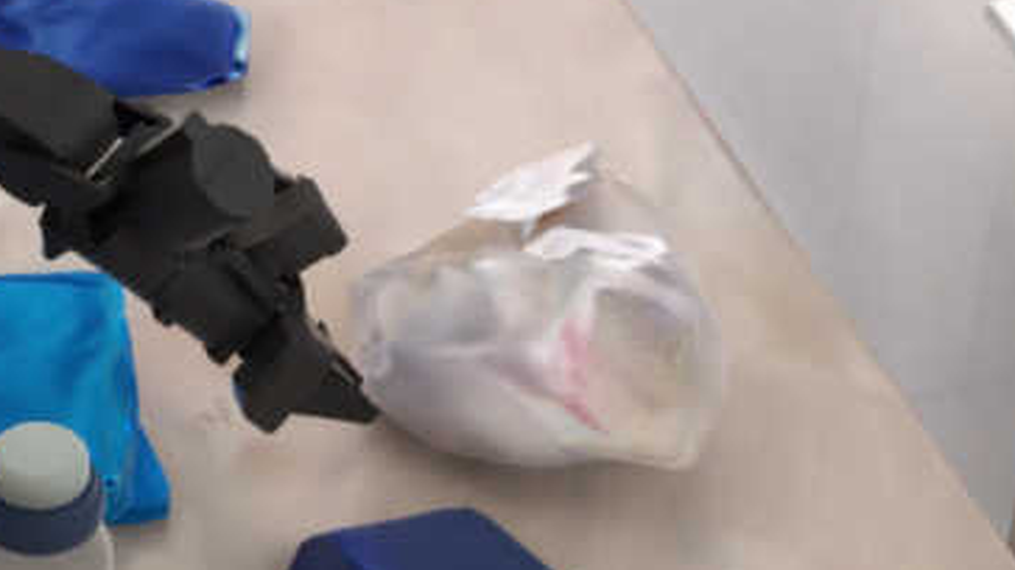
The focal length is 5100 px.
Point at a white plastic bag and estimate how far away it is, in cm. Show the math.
Pixel: (555, 322)
Edges: (397, 418), (696, 274)
Apparent size = sqrt((696 - 397)^2 + (418 - 274)^2) = 332 px
Physical size ≈ 20.3 cm
Distance = focal length * physical size / apparent size = 5100 * 20.3 / 332 = 311.8 cm
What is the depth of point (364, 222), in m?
3.304
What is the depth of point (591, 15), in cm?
347.3
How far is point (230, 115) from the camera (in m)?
3.374
